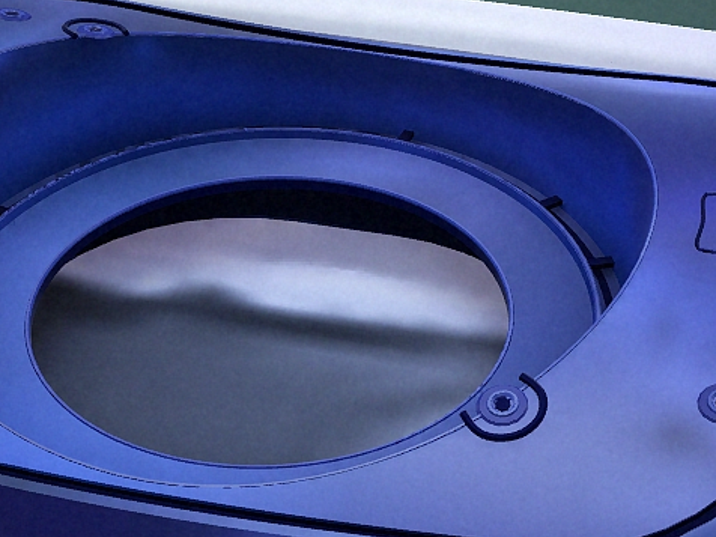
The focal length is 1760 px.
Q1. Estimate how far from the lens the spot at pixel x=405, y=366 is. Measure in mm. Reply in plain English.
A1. The camera is separated from the spot at pixel x=405, y=366 by 371 millimetres.

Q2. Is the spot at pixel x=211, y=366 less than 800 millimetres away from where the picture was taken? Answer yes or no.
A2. Yes

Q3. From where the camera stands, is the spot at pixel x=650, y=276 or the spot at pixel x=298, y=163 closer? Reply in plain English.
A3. Out of the spot at pixel x=650, y=276 and the spot at pixel x=298, y=163, closest to the camera is the spot at pixel x=650, y=276.

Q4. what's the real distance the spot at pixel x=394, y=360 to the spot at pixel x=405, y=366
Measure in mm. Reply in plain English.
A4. The distance from the spot at pixel x=394, y=360 to the spot at pixel x=405, y=366 is 3 millimetres.

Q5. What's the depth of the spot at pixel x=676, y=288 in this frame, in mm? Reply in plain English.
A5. The estimated depth of the spot at pixel x=676, y=288 from the camera is 303 millimetres.

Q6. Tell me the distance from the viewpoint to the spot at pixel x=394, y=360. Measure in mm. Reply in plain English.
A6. The spot at pixel x=394, y=360 sits 373 millimetres from the camera.

